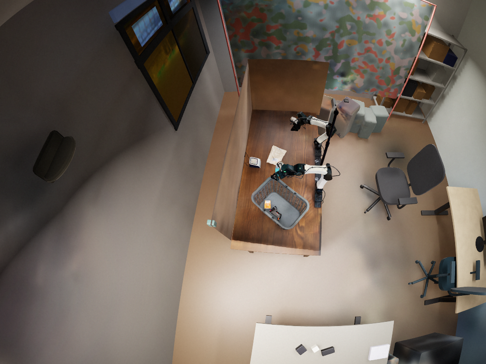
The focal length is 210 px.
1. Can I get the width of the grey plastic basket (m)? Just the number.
0.31
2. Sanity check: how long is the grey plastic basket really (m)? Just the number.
0.44
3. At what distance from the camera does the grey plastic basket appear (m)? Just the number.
1.86
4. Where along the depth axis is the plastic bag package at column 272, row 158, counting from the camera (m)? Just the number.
2.18
